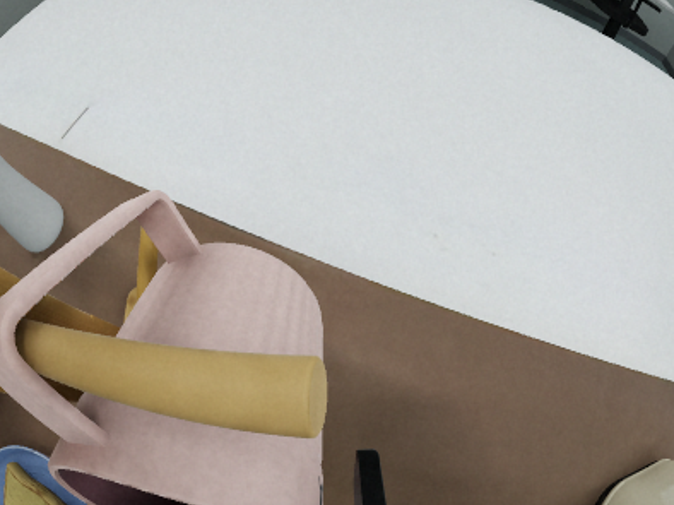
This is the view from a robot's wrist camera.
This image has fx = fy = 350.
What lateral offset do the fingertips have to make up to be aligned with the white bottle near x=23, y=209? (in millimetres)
Left 303 millimeters

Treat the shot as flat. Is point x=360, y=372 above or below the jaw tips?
Above

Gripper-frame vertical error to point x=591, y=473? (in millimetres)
Down 183 millimeters

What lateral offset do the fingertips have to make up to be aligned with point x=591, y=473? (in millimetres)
Right 255 millimeters

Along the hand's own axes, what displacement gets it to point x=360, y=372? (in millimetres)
Right 31 millimeters / down 88 millimeters / forward 150 millimeters

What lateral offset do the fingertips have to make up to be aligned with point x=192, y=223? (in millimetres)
Left 126 millimeters

